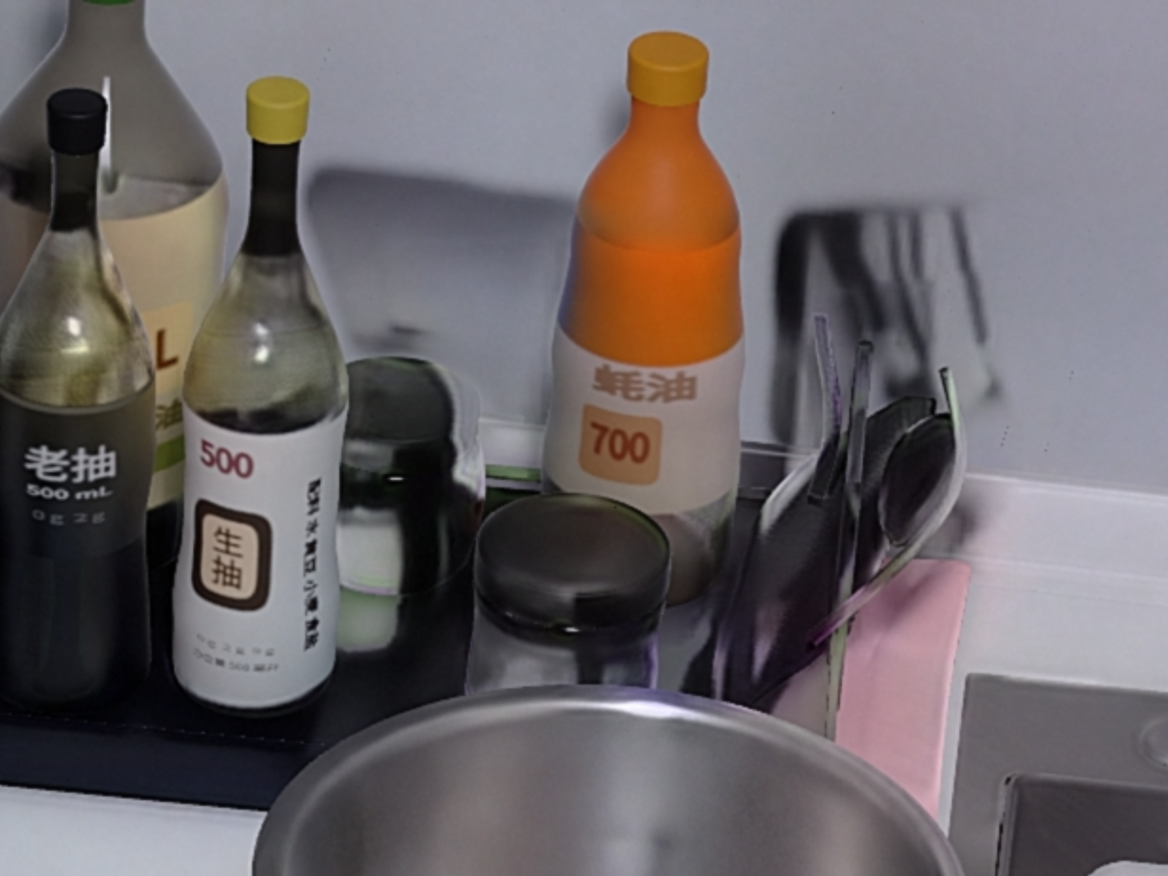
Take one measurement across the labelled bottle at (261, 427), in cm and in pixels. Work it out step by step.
True size ≈ 6.2 cm
Edge pixels: (184, 425), (344, 431)
Size in pixels = √((344 - 184)² + (431 - 425)²) = 160 px
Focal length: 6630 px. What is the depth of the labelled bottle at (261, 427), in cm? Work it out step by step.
Depth = focal length · true size / size in pixels = 6630 · 6.2 / 160 = 256.9 cm
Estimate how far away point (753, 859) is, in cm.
250.7
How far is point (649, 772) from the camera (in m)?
2.51
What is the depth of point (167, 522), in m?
2.69
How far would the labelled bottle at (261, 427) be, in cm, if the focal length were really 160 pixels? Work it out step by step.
Depth = focal length · true size / size in pixels = 160 · 6.2 / 160 = 6.2 cm
